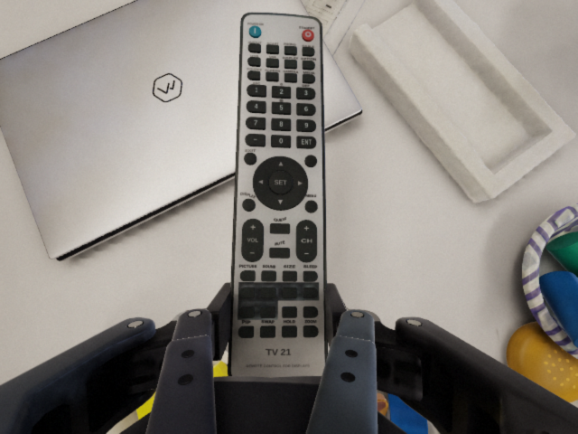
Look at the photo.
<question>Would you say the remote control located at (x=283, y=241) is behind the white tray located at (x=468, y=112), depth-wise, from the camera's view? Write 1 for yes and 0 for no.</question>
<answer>0</answer>
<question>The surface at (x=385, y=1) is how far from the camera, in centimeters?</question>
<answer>Roughly 30.8 cm.</answer>
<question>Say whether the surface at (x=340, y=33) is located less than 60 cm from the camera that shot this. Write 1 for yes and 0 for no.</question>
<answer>1</answer>
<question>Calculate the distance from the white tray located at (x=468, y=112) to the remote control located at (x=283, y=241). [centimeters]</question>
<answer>Roughly 27.3 cm.</answer>
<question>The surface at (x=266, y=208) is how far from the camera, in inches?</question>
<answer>Roughly 5.3 in.</answer>
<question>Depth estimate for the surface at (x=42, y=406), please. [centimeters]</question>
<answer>Roughly 6.0 cm.</answer>
